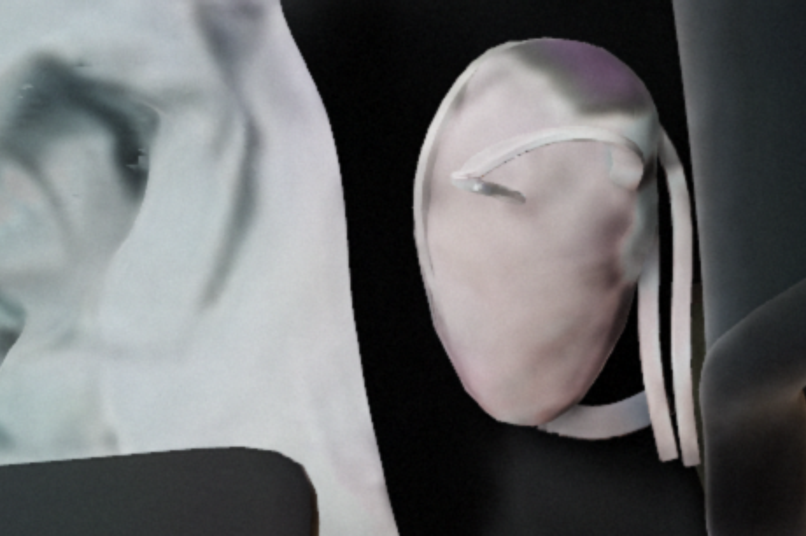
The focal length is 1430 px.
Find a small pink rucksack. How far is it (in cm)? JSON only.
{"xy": [517, 126], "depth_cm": 57.8}
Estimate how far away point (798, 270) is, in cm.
43.5
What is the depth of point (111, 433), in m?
0.58
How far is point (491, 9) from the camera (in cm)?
77.8
